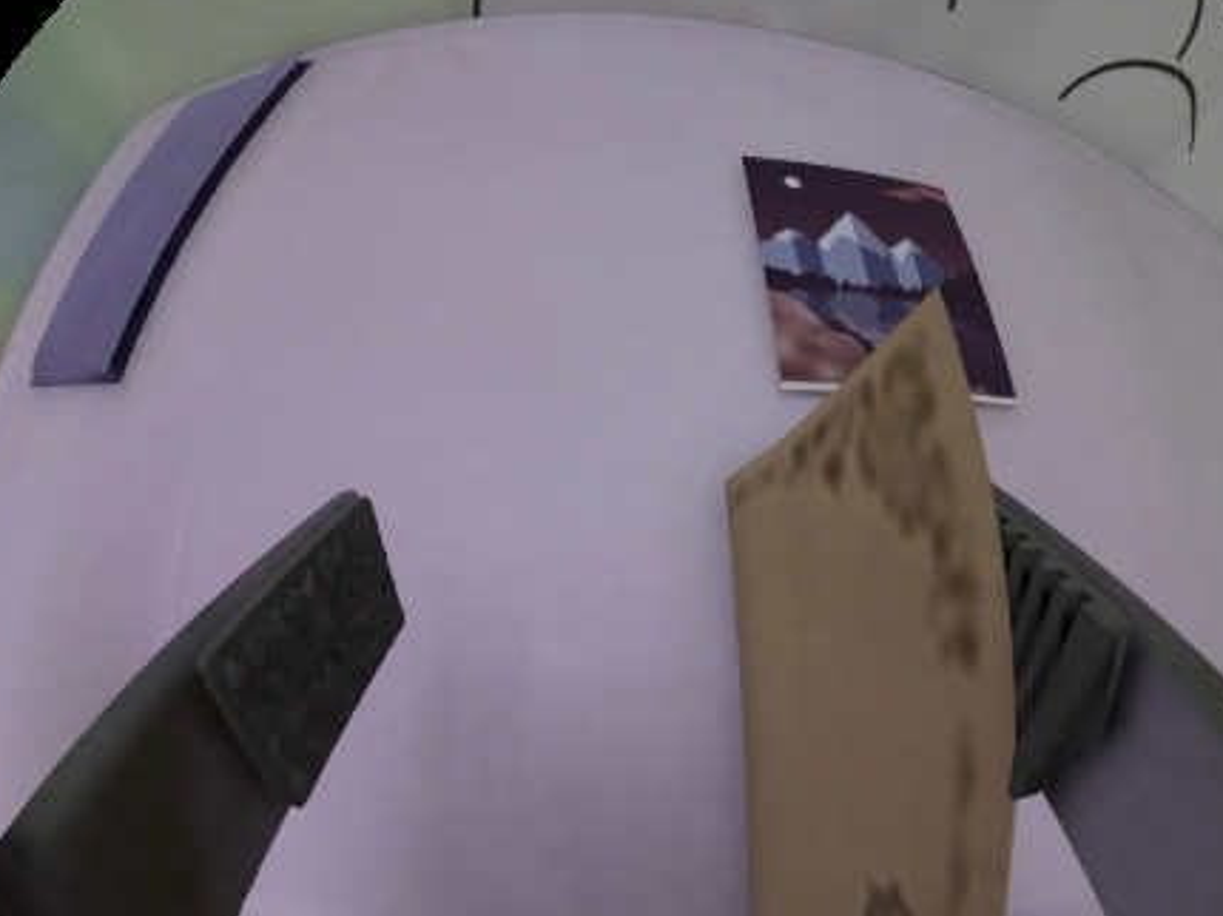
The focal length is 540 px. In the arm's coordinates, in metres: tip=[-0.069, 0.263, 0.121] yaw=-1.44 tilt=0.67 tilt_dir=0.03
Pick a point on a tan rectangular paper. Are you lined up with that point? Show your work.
Tan rectangular paper: at (834, 504)
Going straight down, the gripper lands at: (641, 593)
Gap right in the image: about 0.032 m
Gap up in the image: about 0.010 m
Image right, in the arm's axes = (cos(yaw), sin(yaw)) = (cos(-1.44), sin(-1.44)) = (0.130, -0.991)
Image up, in the arm's axes = (-sin(yaw), cos(yaw)) = (0.991, 0.130)
Move = gap right * image right + gap up * image up = 0.032 * (0.130, -0.991) + 0.010 * (0.991, 0.130) = (0.014, -0.030) m
Goal = tip + move = (-0.069, 0.263) + (0.014, -0.030) = (-0.055, 0.233) m
Length of the move = sqrt(0.014^2 + (-0.030)^2) = 0.033 m
Lined up (within 0.02 m)? 0.033 >= 0.02, so no
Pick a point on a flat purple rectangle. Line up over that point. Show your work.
Flat purple rectangle: at (135, 248)
Going straight down, the gripper lands at: (641, 593)
Gap right in the image: about -0.238 m
Gap up in the image: about 0.156 m
Image right, in the arm's axes = (cos(yaw), sin(yaw)) = (cos(-1.44), sin(-1.44)) = (0.130, -0.991)
Image up, in the arm's axes = (-sin(yaw), cos(yaw)) = (0.991, 0.130)
Move = gap right * image right + gap up * image up = -0.238 * (0.130, -0.991) + 0.156 * (0.991, 0.130) = (0.124, 0.256) m
Goal = tip + move = (-0.069, 0.263) + (0.124, 0.256) = (0.055, 0.519) m
Length of the move = sqrt(0.124^2 + 0.256^2) = 0.284 m
Lined up before moving (within 0.02 m)? 0.284 >= 0.02, so no
